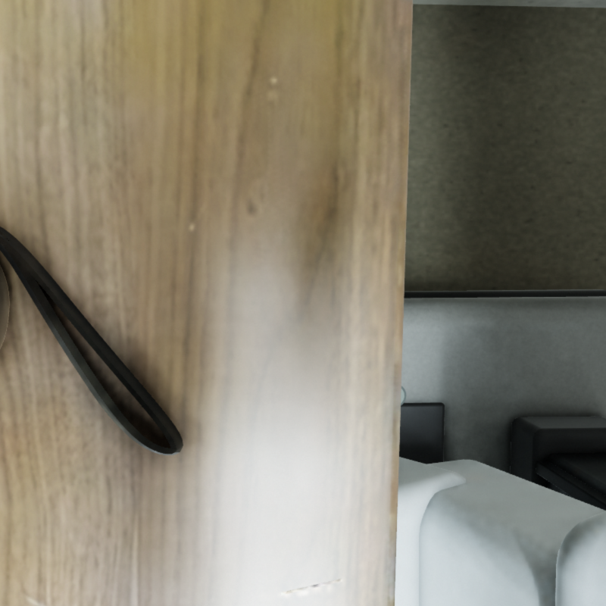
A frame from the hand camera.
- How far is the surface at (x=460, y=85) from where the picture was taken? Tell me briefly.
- The camera is 117.9 centimeters from the surface at (x=460, y=85).
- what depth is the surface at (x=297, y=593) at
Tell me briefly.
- Depth: 30.1 centimeters.
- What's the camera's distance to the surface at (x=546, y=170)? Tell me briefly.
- It's roughly 119.9 centimeters from the lens.
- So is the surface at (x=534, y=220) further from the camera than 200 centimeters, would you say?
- no
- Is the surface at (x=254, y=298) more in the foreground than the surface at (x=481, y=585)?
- yes
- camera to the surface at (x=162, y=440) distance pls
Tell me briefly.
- That's 29.2 centimeters.
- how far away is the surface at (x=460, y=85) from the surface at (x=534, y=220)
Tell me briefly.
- About 24.1 centimeters.
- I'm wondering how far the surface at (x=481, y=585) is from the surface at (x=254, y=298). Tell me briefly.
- About 49.7 centimeters.
